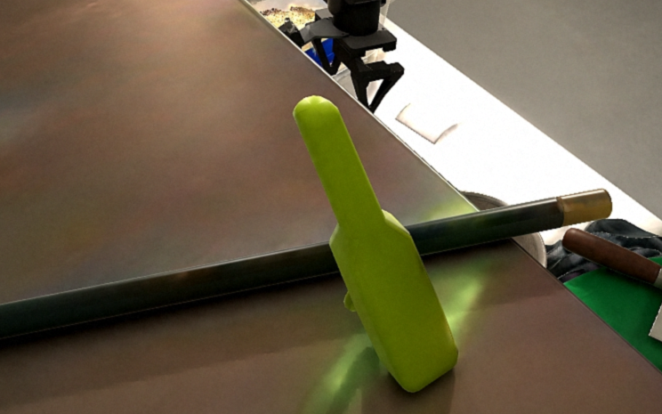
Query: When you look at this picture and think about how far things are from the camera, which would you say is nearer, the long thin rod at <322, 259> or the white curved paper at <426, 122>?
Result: Of the long thin rod at <322, 259> and the white curved paper at <426, 122>, the shallower in depth is the long thin rod.
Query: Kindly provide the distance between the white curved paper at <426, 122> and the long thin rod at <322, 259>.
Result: The white curved paper at <426, 122> and the long thin rod at <322, 259> sit about 75.2 cm from each other.
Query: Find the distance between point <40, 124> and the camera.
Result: Seen from the camera, point <40, 124> lies at a depth of 38.1 cm.
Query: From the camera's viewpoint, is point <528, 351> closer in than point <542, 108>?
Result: Yes.
